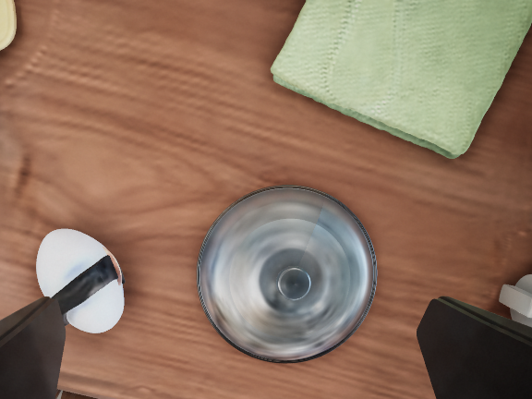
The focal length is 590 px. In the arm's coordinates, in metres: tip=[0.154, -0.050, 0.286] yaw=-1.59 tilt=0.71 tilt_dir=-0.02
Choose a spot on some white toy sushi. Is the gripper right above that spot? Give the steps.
White toy sushi: at (70, 251)
Where the gripper would land: (207, 212)
Error right in the picture: about -0.065 m
Error up in the picture: about -0.015 m
Picture right, in the arm's axes = (cos(yaw), sin(yaw)) = (cos(-1.59), sin(-1.59)) = (-0.019, -1.000)
Picture up, in the arm's axes = (-sin(yaw), cos(yaw)) = (1.000, -0.019)
Move = error right * picture right + error up * picture up = -0.065 * (-0.019, -1.000) + (-0.015) * (1.000, -0.019) = (-0.014, 0.065) m
Goal = tip + move = (0.154, -0.050) + (-0.014, 0.065) = (0.140, 0.015) m
Length of the move = sqrt((-0.014)^2 + 0.065^2) = 0.066 m
Lined up (within 0.02 m)? 0.066 >= 0.02, so no
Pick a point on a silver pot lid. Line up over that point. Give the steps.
Silver pot lid: at (318, 261)
Where the gripper would land: (207, 212)
Error right in the picture: about 0.053 m
Error up in the picture: about -0.023 m
Picture right, in the arm's axes = (cos(yaw), sin(yaw)) = (cos(-1.59), sin(-1.59)) = (-0.019, -1.000)
Picture up, in the arm's axes = (-sin(yaw), cos(yaw)) = (1.000, -0.019)
Move = error right * picture right + error up * picture up = 0.053 * (-0.019, -1.000) + (-0.023) * (1.000, -0.019) = (-0.024, -0.053) m
Goal = tip + move = (0.154, -0.050) + (-0.024, -0.053) = (0.130, -0.103) m
Length of the move = sqrt((-0.024)^2 + (-0.053)^2) = 0.058 m
Already lined up (within 0.02 m)? 0.058 >= 0.02, so no
